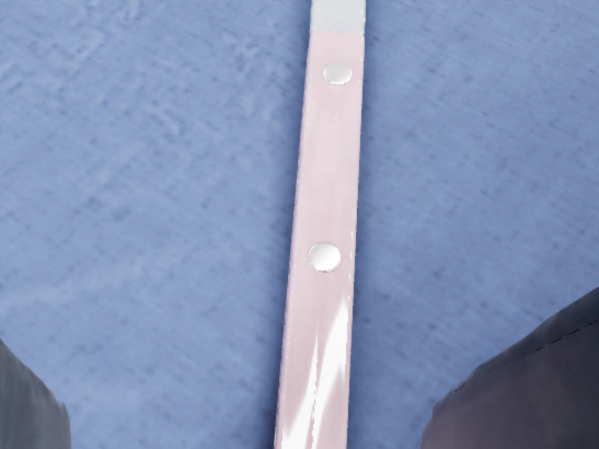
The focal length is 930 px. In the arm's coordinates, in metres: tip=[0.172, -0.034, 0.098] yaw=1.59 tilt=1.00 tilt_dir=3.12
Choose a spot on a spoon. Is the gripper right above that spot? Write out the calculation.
Spoon: pixel (333, 168)
Spot straight below the gripper: below the picture
Error right in the picture ≈ 0.021 m
Error up in the picture ≈ 0.070 m
Picture right, in the arm's axes = (cos(yaw), sin(yaw)) = (cos(1.59), sin(1.59)) = (-0.019, 1.000)
Picture up, in the arm's axes = (-sin(yaw), cos(yaw)) = (-1.000, -0.019)
Move = error right × picture right + error up × picture up = 0.021 × (-0.019, 1.000) + 0.070 × (-1.000, -0.019) = (-0.070, 0.020) m
Goal = tip + move = (0.172, -0.034) + (-0.070, 0.020) = (0.102, -0.014) m
Distance to move = √((-0.070)² + 0.020²) = 0.073 m
Lined up (within 0.02 m)? 0.073 ≥ 0.02, so no
